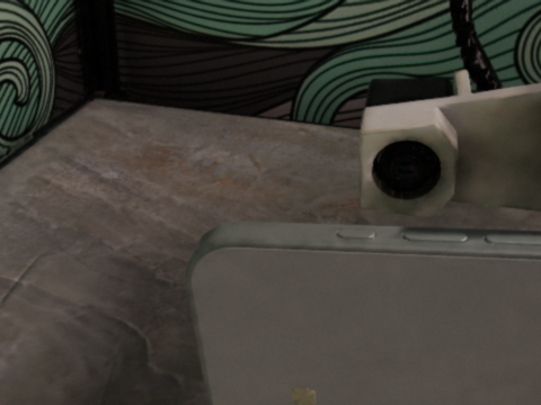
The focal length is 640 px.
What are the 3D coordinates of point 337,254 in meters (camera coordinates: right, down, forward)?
(0.012, 0.010, 0.117)

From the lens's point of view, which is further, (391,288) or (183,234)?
(183,234)

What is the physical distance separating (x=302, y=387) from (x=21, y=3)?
1.888 feet

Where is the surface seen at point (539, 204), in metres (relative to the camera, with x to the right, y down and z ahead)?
(0.093, 0.001, 0.223)

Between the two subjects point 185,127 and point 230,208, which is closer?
point 230,208

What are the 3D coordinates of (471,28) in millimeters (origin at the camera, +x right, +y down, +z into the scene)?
(78, -68, 252)

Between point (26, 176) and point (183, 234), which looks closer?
point (183, 234)

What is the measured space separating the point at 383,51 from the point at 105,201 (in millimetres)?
344

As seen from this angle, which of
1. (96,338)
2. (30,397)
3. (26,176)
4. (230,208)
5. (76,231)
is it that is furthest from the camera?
(26,176)

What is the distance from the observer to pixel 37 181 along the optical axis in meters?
0.524

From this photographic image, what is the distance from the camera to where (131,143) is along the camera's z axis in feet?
1.945

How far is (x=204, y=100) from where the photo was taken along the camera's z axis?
0.746 metres

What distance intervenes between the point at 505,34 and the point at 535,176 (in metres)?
0.479

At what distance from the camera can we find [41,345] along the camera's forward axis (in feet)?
1.179

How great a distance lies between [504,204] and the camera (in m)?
0.225

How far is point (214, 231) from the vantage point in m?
0.126

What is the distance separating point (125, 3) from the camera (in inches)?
28.04

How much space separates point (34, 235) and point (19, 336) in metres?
0.107

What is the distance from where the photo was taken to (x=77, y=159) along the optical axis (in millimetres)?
561

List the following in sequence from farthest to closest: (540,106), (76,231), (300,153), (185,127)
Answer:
(185,127) → (300,153) → (76,231) → (540,106)

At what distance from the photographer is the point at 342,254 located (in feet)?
0.385

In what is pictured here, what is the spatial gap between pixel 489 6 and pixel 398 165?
1.622ft

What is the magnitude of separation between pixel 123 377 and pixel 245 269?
24.4cm
